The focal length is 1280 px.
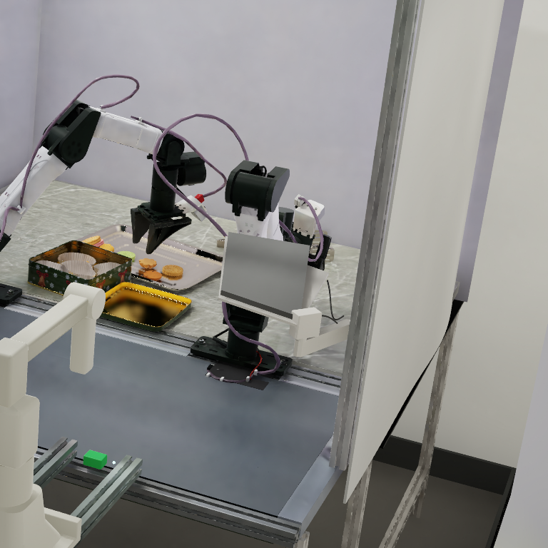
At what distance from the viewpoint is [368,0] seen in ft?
9.973

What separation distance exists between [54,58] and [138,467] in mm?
1573

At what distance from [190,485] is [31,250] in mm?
1038

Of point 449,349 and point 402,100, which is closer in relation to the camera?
point 402,100

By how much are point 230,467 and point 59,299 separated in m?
0.730

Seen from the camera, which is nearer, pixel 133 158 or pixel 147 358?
pixel 147 358

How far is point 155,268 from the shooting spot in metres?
2.967

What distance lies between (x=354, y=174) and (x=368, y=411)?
1032 millimetres

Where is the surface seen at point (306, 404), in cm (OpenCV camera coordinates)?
(6.2, 24.9, 243.4)

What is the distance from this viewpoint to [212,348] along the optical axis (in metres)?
2.576

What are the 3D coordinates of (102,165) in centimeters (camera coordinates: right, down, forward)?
(-45.8, -29.0, 340.9)

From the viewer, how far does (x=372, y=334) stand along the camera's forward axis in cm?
214.9

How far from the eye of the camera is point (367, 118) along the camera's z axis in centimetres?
313.2

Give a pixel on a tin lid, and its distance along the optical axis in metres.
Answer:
[128, 305], 2.764 metres

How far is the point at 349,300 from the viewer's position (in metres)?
2.928

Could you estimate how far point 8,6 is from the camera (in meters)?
3.173

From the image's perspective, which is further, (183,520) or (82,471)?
(183,520)

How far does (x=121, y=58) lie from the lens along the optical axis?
3302 mm
